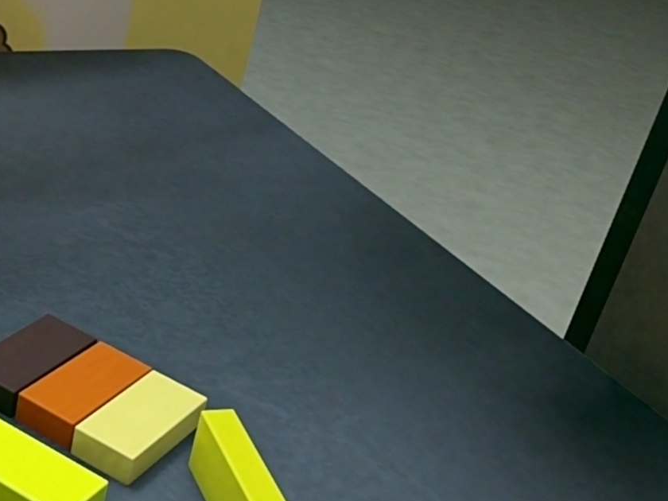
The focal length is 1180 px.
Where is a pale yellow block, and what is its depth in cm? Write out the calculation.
Position in the image: (141, 436)
Edges: (115, 398), (163, 455)
Apparent span = sqrt((163 - 115)**2 + (455 - 398)**2) = 75 px
Real span ~ 3.1 cm
Depth = focal length * real span / apparent span = 1180 * 3.1 / 75 = 48.8 cm
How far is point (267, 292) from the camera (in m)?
0.623
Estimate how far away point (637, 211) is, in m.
0.652
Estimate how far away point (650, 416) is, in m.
0.591
